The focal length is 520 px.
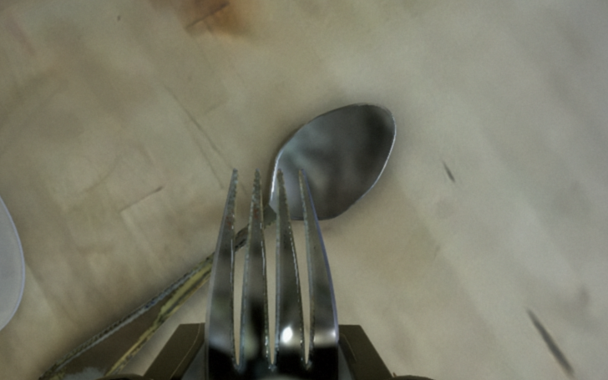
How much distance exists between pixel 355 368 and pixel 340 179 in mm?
147

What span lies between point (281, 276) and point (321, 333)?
1.4 centimetres

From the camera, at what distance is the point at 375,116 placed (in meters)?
0.225

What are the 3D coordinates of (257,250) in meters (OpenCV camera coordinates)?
(-0.010, 0.013, 0.107)

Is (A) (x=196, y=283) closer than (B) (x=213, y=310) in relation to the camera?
No

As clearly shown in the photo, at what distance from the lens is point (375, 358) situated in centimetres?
9.5

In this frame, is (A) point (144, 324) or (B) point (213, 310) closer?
(B) point (213, 310)

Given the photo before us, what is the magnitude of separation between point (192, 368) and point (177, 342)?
12mm

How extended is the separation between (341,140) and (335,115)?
1.2cm

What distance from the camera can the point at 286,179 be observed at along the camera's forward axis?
0.235 m

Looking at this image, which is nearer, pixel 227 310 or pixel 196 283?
pixel 227 310

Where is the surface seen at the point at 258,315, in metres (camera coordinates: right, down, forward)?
(-0.009, 0.025, 0.103)

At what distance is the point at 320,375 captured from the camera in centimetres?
10.3

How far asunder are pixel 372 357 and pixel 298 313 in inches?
0.67

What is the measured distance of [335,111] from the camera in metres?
0.228

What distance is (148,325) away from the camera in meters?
0.220

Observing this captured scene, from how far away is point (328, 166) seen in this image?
9.20 inches

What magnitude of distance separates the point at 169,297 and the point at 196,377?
0.132 m

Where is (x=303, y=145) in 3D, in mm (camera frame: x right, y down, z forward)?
(0, -20, 233)

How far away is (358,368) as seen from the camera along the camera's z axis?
0.294 feet

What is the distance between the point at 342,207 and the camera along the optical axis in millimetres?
230
